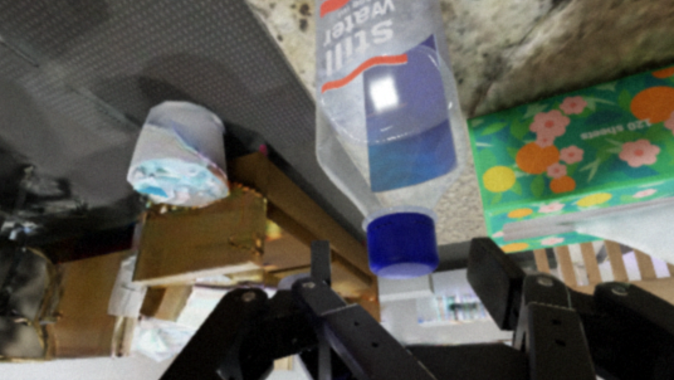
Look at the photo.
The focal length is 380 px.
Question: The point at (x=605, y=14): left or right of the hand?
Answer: right

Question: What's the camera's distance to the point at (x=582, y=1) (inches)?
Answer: 9.2 in

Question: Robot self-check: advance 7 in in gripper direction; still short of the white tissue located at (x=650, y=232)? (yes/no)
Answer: no

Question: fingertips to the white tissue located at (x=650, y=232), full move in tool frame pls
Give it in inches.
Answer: right: 8.9 in, down: 1.4 in, forward: 4.7 in

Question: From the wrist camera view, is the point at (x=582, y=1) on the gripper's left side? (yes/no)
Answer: no

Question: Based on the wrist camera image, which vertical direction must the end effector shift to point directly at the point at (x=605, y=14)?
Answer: up

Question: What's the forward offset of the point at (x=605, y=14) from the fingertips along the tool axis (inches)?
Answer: 4.7 in

